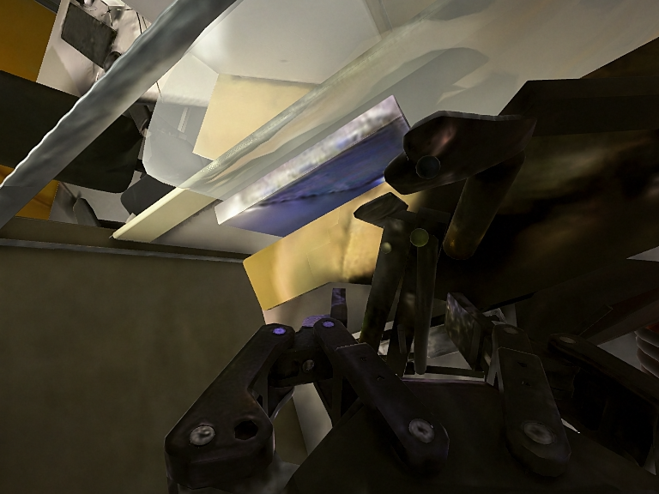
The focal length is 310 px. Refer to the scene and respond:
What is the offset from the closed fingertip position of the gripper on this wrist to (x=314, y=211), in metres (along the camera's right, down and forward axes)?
(-0.046, -0.057, 0.055)

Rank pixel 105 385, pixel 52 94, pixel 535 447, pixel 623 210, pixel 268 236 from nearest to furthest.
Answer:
pixel 535 447 → pixel 623 210 → pixel 105 385 → pixel 268 236 → pixel 52 94

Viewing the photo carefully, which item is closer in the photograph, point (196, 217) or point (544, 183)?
point (544, 183)

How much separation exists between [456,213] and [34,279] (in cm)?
24.8

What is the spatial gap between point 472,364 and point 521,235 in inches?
2.92

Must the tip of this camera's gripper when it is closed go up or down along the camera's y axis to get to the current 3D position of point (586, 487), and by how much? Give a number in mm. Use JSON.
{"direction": "down", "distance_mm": 17}

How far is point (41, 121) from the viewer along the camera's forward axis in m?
1.113

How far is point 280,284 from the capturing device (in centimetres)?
23.2

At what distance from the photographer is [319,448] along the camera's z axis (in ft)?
0.236

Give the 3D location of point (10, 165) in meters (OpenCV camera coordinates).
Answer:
(-1.240, -0.319, 1.220)

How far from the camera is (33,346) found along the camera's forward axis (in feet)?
0.590

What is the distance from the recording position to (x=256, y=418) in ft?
0.248

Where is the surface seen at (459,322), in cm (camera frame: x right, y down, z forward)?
(6.1, 3.5, 14.8)

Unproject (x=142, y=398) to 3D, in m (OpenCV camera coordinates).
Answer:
(-0.130, 0.105, 0.218)

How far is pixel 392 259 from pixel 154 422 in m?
0.208

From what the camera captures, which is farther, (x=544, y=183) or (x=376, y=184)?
(x=376, y=184)

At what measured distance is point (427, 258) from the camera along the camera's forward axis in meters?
0.110

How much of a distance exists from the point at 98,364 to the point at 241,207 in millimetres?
140

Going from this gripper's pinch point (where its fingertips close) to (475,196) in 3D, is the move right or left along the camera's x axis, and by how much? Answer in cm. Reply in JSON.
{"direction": "right", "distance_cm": 2.6}

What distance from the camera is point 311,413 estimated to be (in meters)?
0.335

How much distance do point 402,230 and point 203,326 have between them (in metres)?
0.231

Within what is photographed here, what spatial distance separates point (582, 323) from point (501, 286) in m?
0.036

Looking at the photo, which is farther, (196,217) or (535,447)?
(196,217)

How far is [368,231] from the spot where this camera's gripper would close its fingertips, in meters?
0.053

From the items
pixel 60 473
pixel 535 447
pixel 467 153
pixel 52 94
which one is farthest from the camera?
pixel 52 94

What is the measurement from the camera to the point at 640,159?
145 millimetres

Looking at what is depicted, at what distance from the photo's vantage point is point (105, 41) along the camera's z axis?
117.8cm
